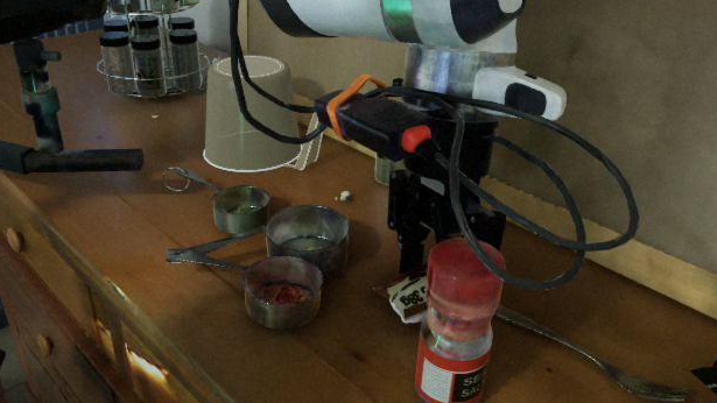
Operator: What's nearer the camera in this picture, point (595, 306) or the spice jar near (183, 59)?
Robot: Going with point (595, 306).
Operator: How far from the camera would you say the red container near (452, 355) is? Report lengths in cm. A rough figure will do.
Robot: I'd estimate 45 cm.
Operator: I'd like the distance from the camera to the large measuring cup near (334, 228). Report lengths in cm. A rough figure will do.
Robot: About 67 cm.
Operator: How far does the camera sit from point (428, 280)? Report lengths in cm. A rough figure will do.
Robot: About 44 cm from the camera.
